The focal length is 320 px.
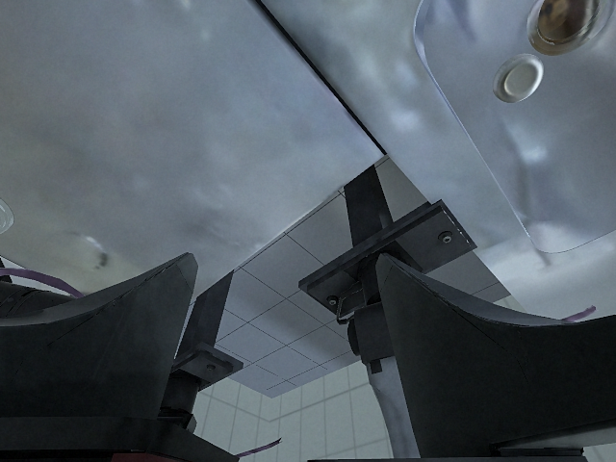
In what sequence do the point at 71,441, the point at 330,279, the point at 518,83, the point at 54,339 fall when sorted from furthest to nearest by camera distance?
the point at 518,83 → the point at 330,279 → the point at 54,339 → the point at 71,441

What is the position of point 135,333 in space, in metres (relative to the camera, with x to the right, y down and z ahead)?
(-0.053, 0.031, 0.097)

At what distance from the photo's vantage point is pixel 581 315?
302mm

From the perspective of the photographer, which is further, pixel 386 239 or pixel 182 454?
pixel 386 239

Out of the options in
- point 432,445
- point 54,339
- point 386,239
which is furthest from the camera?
point 386,239

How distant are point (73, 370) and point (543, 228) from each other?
52.6cm

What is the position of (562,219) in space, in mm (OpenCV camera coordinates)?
(347, -15, 433)

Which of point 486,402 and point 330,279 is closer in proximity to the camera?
point 486,402

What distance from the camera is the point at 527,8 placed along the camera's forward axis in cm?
41.4

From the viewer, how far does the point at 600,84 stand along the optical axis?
47.1 centimetres

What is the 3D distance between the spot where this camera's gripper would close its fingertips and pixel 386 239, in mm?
275

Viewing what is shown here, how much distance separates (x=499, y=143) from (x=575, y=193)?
0.137 meters

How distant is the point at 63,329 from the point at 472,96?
1.839 ft

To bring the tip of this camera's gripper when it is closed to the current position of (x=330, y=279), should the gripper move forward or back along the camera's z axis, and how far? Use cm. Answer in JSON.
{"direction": "forward", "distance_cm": 28.8}

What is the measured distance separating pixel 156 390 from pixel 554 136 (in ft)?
2.081

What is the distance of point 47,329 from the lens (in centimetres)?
6.5

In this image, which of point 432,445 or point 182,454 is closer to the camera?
point 182,454

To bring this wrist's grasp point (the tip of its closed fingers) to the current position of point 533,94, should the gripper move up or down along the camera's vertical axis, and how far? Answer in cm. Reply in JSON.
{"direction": "up", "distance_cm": 21.5}

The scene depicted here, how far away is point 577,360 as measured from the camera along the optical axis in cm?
4.8

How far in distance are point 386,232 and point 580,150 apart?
1.122 feet

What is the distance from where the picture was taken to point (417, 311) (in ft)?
0.348

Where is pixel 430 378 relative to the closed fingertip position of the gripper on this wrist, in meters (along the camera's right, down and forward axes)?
(0.048, 0.037, -0.047)

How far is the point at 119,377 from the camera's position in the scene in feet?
0.296

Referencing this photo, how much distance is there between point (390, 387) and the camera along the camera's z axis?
10.77 inches

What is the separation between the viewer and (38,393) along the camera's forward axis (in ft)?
0.206

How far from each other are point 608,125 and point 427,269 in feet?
1.145

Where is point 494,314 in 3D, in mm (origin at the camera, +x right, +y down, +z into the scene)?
(45, 20, 76)
